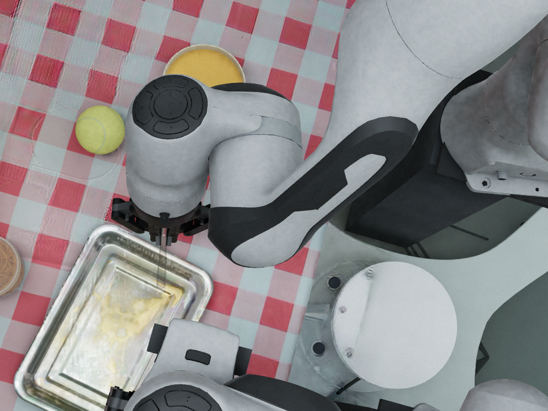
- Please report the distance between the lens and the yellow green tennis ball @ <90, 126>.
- ~1.24 m
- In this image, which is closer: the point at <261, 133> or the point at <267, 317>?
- The point at <261, 133>
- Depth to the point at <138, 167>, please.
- ~0.92 m
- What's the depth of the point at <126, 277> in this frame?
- ~1.28 m
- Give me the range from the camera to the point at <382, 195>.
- ~1.66 m
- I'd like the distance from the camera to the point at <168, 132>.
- ~0.86 m
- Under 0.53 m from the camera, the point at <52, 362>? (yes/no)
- No
